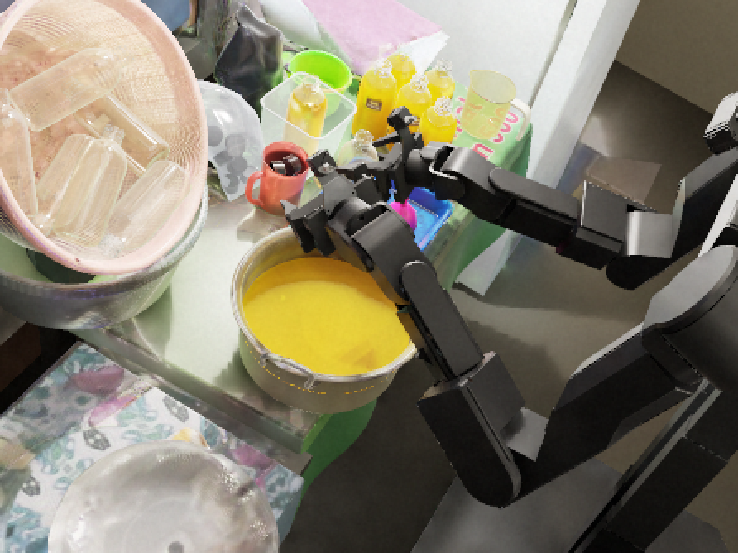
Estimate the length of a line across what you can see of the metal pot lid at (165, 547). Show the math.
Real size: about 26.1 cm
Endpoints: (48, 547), (277, 547)
Size in pixels = 277 - 48 = 229 px
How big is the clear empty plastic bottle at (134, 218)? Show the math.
Real size: about 16.1 cm
Endpoints: (102, 254), (181, 168)
Size in pixels = sqrt((181 - 102)^2 + (254 - 168)^2) = 117 px
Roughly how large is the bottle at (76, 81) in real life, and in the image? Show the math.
Real size: about 16.2 cm
Endpoints: (20, 113), (129, 52)
Size in pixels = sqrt((129 - 20)^2 + (113 - 52)^2) = 125 px
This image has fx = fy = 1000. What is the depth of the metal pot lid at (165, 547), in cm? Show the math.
Depth = focal length * real size / size in pixels = 1000 * 26.1 / 229 = 114.0 cm
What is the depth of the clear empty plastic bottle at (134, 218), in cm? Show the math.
Depth = focal length * real size / size in pixels = 1000 * 16.1 / 117 = 137.6 cm
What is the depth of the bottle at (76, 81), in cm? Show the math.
Depth = focal length * real size / size in pixels = 1000 * 16.2 / 125 = 129.6 cm
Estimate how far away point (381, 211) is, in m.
1.252
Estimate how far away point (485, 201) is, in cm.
150.2
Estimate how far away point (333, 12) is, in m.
1.841
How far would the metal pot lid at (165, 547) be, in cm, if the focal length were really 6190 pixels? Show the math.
Depth = focal length * real size / size in pixels = 6190 * 26.1 / 229 = 705.5 cm
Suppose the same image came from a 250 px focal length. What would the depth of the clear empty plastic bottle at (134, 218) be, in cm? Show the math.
Depth = focal length * real size / size in pixels = 250 * 16.1 / 117 = 34.4 cm
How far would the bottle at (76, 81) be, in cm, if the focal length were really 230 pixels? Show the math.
Depth = focal length * real size / size in pixels = 230 * 16.2 / 125 = 29.8 cm
